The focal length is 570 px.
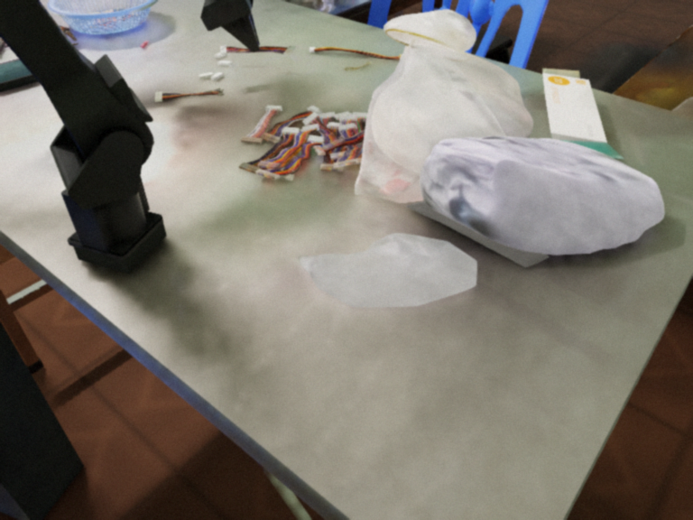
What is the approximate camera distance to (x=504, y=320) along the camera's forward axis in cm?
49.4

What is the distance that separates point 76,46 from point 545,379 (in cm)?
91.7

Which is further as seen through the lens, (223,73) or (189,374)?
(223,73)

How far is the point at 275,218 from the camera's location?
0.60 metres

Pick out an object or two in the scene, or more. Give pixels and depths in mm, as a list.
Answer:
- translucent plastic bag [415,282]: 514 mm
- wire harness [280,146]: 709 mm

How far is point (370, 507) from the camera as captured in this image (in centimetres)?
37.0

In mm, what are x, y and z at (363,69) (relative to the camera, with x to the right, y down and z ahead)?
(26, -296, 892)

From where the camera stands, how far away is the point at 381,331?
1.587ft

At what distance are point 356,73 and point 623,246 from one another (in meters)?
0.49

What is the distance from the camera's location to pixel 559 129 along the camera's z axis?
691 millimetres

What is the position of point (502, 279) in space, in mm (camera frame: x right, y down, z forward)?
(145, 18, 533)

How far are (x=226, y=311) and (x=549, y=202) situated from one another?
12.52 inches

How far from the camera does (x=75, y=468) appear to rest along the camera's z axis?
1.20 meters

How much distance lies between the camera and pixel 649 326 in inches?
19.26

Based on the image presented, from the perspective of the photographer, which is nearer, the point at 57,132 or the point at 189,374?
the point at 189,374

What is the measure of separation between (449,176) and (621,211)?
6.70 inches

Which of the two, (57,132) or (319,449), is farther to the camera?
(57,132)

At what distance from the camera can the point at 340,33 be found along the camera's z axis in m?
1.01
